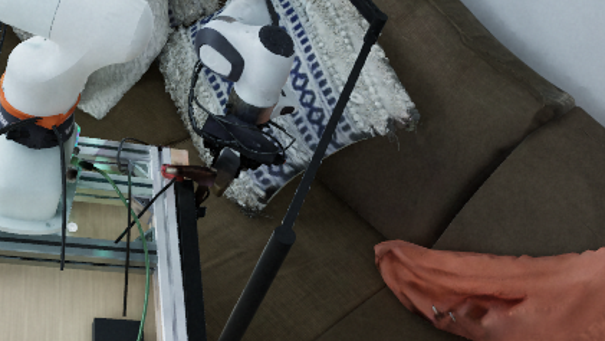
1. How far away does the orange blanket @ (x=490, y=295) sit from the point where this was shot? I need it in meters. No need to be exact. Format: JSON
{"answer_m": 2.3}
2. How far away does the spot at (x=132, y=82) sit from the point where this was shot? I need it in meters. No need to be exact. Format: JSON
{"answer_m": 2.5}
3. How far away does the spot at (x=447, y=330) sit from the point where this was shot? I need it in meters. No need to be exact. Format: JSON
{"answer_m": 2.3}
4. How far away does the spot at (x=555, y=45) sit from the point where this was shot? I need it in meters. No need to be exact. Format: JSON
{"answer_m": 2.5}
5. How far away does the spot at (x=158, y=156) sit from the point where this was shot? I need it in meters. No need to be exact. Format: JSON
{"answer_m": 2.0}
